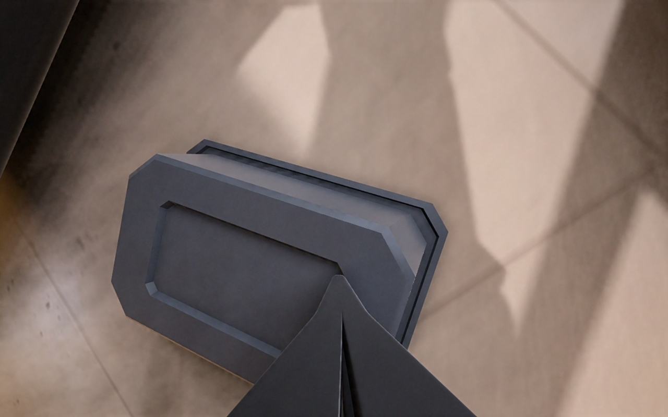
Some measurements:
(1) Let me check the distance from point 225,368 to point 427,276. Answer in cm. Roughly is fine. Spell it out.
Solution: twelve centimetres
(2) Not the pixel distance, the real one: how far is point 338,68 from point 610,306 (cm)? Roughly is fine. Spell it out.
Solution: twenty centimetres
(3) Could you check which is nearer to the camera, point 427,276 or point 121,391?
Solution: point 427,276
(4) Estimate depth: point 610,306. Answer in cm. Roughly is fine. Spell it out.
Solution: thirteen centimetres
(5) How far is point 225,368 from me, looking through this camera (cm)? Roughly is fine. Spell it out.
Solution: thirteen centimetres
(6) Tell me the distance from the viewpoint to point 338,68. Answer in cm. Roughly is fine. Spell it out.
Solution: sixteen centimetres
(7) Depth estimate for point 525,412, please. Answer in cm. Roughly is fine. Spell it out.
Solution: fifteen centimetres
